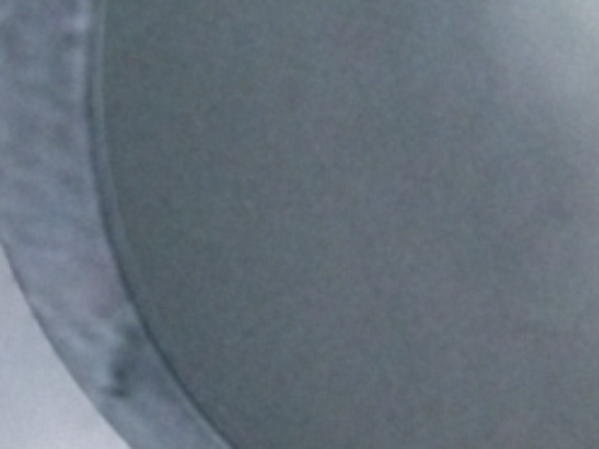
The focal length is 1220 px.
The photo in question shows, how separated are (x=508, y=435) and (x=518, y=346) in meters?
0.012

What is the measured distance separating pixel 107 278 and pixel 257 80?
0.033 meters

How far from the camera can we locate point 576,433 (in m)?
0.159

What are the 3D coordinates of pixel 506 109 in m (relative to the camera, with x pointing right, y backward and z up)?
(0.027, -0.159, 0.015)

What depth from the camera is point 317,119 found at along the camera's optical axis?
14.3 cm

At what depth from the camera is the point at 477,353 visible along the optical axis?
0.517 feet

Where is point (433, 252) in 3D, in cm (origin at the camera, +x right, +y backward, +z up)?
(1.7, -15.7, -0.4)

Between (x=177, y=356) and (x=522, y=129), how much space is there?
0.210ft

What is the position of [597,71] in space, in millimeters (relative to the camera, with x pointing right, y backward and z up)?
(40, -160, 20)

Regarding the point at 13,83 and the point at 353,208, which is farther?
the point at 353,208

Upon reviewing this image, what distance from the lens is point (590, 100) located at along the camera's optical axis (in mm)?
162

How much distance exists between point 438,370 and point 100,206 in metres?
0.063

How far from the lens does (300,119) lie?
0.461 ft

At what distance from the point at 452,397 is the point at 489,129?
1.38 inches

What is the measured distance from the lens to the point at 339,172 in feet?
0.482

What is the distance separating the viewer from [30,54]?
9.5 centimetres

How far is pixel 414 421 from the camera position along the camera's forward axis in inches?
5.88

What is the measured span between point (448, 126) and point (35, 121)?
0.070 metres

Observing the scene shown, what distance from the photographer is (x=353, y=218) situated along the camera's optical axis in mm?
149
